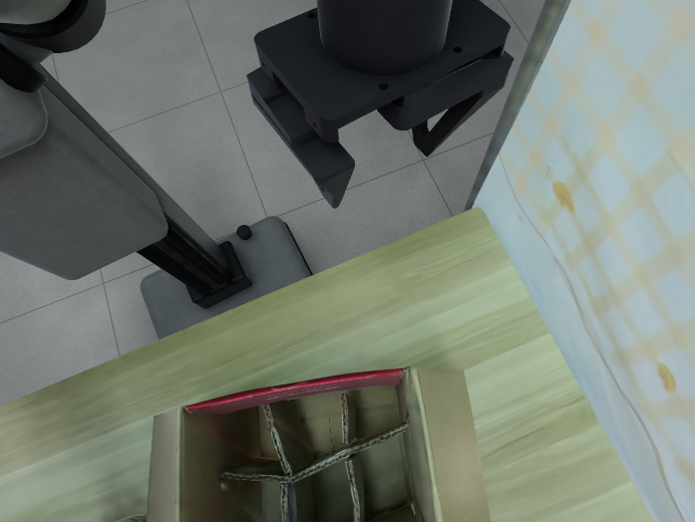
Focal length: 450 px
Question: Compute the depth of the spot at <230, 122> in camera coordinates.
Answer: 1.745m

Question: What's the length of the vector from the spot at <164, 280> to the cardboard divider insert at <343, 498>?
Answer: 0.937m

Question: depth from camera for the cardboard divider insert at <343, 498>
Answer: 0.617m

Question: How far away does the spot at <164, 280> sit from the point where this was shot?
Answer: 1.340m

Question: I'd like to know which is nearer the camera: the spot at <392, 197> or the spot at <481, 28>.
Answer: The spot at <481, 28>

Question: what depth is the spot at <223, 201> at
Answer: 1.636m

